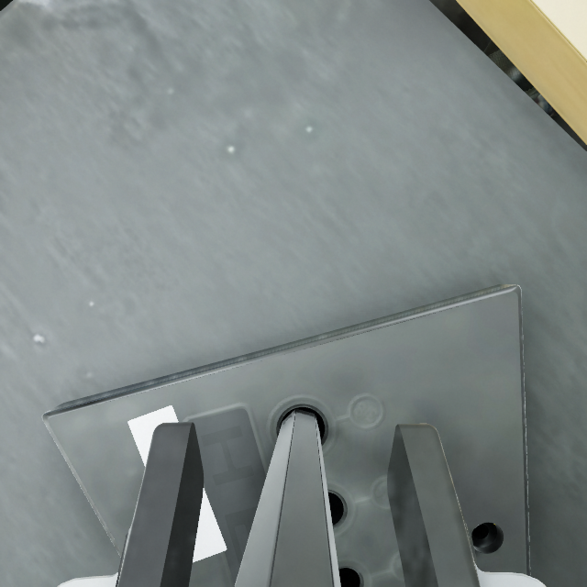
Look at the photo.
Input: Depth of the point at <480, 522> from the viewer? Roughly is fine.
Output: 0.14 m
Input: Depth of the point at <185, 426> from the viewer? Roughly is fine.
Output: 0.10 m
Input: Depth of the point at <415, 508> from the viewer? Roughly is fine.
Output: 0.09 m
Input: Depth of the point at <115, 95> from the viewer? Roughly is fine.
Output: 0.19 m
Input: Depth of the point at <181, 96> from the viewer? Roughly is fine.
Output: 0.19 m
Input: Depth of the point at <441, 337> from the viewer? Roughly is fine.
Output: 0.14 m
